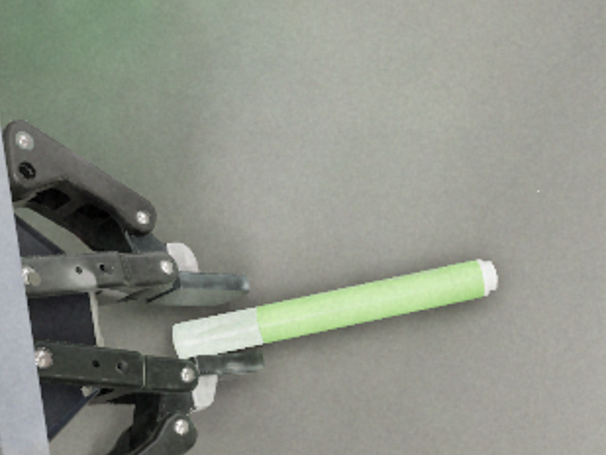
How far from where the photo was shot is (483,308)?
317 mm

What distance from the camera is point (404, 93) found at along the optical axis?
346mm

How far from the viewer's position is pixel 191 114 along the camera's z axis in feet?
1.157

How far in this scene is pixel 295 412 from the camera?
31.2cm

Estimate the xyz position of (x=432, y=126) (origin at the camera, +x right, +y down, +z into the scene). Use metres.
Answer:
(0.057, -0.043, 0.341)

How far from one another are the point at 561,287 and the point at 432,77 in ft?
0.353

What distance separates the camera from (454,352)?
0.313 m

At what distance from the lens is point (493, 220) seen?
327 mm

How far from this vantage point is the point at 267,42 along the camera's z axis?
0.359 m

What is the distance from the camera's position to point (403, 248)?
327 millimetres

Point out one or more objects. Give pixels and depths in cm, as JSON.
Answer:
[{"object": "green marker", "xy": [344, 312], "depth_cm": 30.7}]

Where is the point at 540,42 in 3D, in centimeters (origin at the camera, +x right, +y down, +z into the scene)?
(10.5, -8.0, 34.7)
